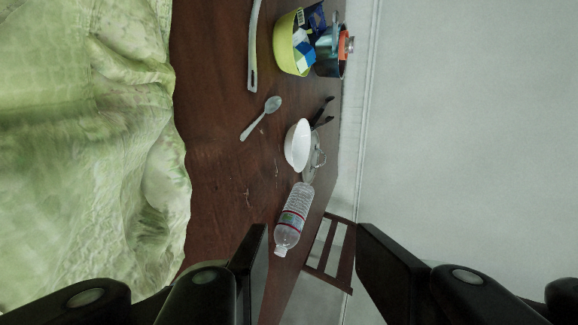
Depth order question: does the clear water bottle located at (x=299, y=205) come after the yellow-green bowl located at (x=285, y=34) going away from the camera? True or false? true
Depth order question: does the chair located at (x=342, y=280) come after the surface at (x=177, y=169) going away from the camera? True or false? true
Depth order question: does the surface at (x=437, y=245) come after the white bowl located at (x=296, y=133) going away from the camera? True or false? true
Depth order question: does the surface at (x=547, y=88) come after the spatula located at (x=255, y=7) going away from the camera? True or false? true
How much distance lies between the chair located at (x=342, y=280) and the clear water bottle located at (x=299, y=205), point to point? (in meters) 0.693 m
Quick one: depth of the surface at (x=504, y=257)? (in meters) 1.128 m
